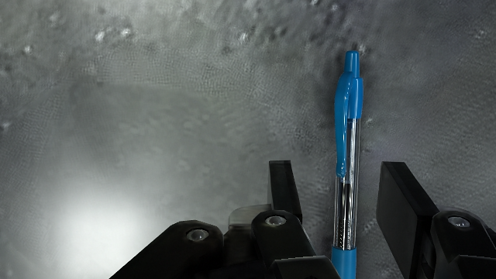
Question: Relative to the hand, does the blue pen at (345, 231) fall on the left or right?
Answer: Right

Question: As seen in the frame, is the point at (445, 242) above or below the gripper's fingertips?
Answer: Below

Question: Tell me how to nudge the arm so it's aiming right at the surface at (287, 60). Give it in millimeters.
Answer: 10 millimeters left, 26 millimeters up

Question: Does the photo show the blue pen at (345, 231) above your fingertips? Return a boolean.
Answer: False

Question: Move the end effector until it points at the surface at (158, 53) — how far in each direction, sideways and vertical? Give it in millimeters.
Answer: 67 millimeters left, 29 millimeters up

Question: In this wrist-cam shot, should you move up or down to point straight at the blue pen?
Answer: Down

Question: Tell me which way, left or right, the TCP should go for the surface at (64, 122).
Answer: Left

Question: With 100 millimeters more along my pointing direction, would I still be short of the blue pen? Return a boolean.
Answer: False

